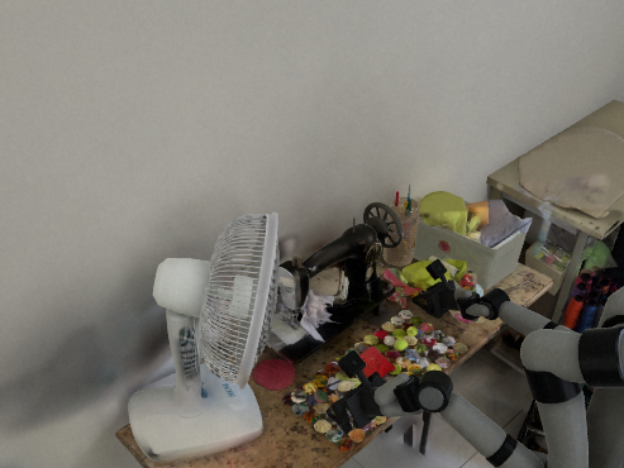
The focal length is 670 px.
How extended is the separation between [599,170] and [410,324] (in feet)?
3.204

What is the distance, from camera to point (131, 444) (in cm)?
144.1

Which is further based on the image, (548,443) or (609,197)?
(609,197)

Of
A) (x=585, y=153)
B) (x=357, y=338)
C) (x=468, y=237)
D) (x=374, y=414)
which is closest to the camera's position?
(x=374, y=414)

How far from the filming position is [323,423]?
4.866 feet

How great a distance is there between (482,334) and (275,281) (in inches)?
28.16

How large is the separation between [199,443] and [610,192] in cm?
151.3

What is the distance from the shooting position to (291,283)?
1.553 m

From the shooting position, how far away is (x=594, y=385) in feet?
3.456

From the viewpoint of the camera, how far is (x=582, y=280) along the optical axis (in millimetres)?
2027

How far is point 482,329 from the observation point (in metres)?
1.743

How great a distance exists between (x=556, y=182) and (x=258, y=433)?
1.317m

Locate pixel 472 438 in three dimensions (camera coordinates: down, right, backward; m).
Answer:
(0.372, 0.293, -1.209)

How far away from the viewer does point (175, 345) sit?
1.365 m

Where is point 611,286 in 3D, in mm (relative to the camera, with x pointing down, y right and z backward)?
(167, 951, -2105)

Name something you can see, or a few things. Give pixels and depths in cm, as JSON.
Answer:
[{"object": "black sewing machine", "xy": [352, 252], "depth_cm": 166.6}, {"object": "multicoloured fabric yo-yo patchwork", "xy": [449, 354], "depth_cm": 165.7}, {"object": "white desk fan", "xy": [201, 402], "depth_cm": 145.5}, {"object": "red dotted fabric circle", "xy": [272, 375], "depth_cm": 160.3}]

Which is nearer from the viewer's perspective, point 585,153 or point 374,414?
point 374,414

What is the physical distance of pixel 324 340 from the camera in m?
1.612
